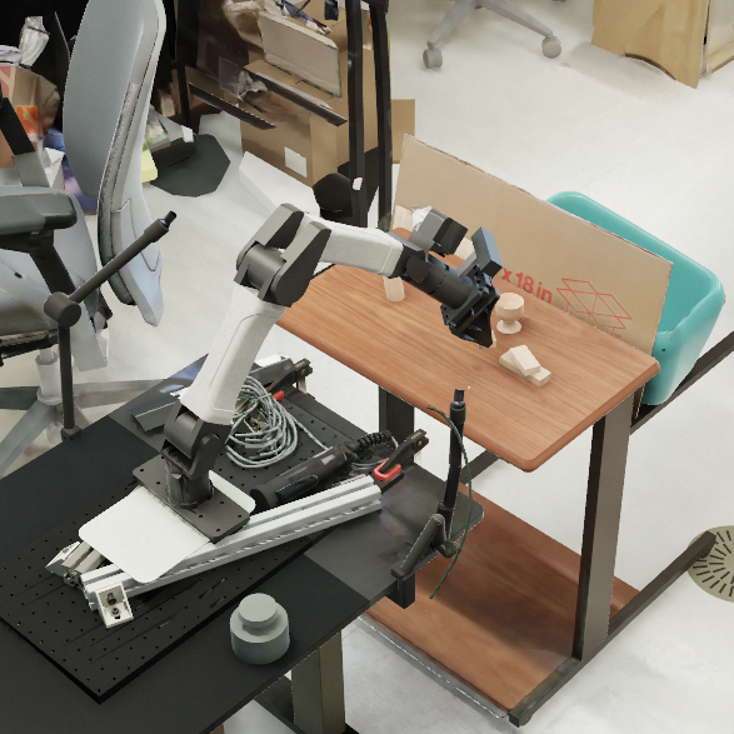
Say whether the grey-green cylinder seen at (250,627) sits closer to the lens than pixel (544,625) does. Yep.
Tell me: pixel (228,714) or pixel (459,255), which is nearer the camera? pixel (228,714)
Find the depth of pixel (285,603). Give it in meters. 2.34
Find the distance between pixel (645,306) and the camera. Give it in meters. 2.70
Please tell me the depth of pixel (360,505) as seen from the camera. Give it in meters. 2.46
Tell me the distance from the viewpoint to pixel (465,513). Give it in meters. 2.48
